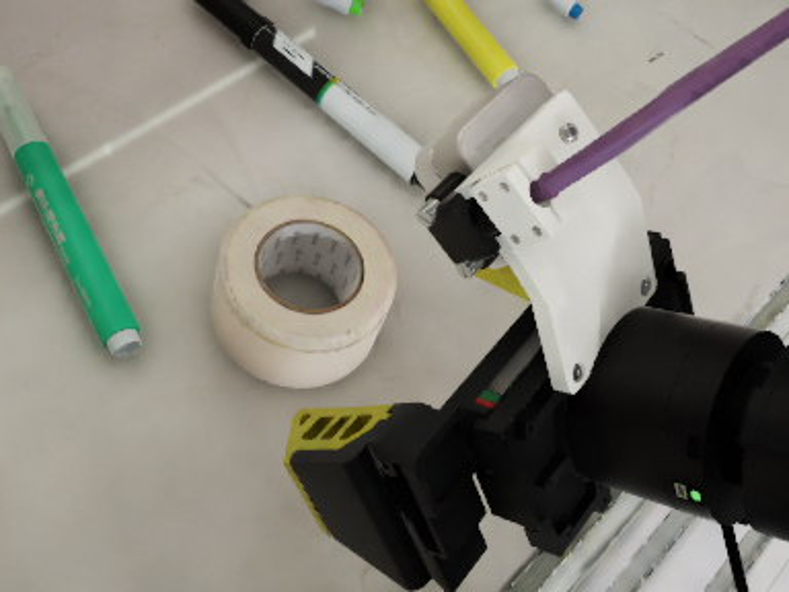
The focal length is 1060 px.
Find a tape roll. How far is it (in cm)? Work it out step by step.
Location: (346, 262)
Opposite edges: (258, 377), (339, 201)
Size in the image = √((339 - 258)² + (377 - 201)²) = 194 px
Physical size ≈ 7.8 cm
Depth = focal length × physical size / size in the image = 1060 × 7.8 / 194 = 42.6 cm
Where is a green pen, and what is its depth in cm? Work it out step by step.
Location: (83, 272)
Opposite edges: (24, 144), (129, 353)
Size in the image = √((129 - 24)² + (353 - 144)²) = 234 px
Physical size ≈ 9.8 cm
Depth = focal length × physical size / size in the image = 1060 × 9.8 / 234 = 44.4 cm
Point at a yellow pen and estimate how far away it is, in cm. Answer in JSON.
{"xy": [475, 40], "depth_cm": 53.3}
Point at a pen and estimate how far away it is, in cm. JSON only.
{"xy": [364, 126], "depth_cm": 48.5}
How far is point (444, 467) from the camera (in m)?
0.301
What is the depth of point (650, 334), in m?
0.306
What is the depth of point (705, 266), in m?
0.521
